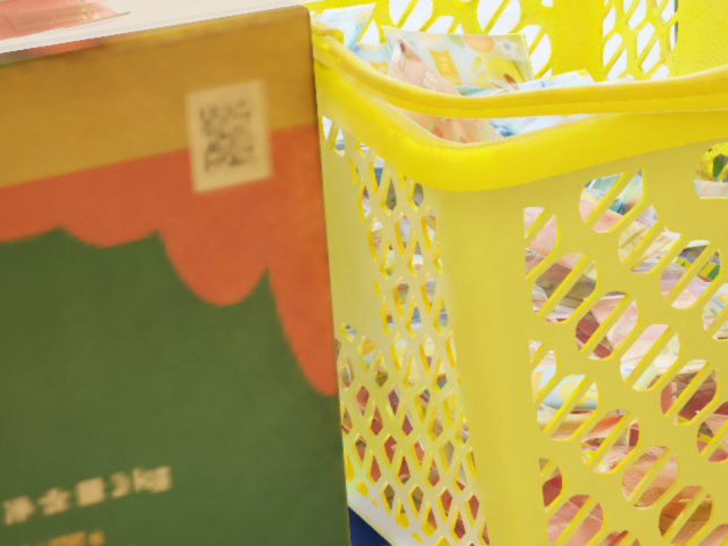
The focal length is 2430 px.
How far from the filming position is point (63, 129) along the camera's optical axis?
896mm

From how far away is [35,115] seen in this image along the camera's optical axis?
2.920ft

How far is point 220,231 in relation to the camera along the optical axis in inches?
36.84

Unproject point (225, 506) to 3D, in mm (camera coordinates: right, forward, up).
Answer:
(-55, 971, -93)

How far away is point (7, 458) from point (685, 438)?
0.26m

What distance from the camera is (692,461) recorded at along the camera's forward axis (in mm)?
947

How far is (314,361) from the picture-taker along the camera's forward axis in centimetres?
97.0

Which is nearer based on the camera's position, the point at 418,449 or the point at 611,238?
the point at 611,238

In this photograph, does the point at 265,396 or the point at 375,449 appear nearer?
the point at 265,396

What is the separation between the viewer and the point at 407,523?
1.10 meters

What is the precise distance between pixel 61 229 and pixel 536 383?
227 millimetres

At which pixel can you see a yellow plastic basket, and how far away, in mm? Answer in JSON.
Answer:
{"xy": [482, 267], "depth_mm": 878}

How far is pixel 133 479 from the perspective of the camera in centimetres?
94.9

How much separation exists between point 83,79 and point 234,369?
136 millimetres

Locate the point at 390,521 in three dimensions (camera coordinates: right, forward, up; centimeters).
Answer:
(1.2, 107.3, -11.0)

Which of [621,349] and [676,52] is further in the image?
[676,52]

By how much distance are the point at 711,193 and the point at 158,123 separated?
1.204ft

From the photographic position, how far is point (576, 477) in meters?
0.93
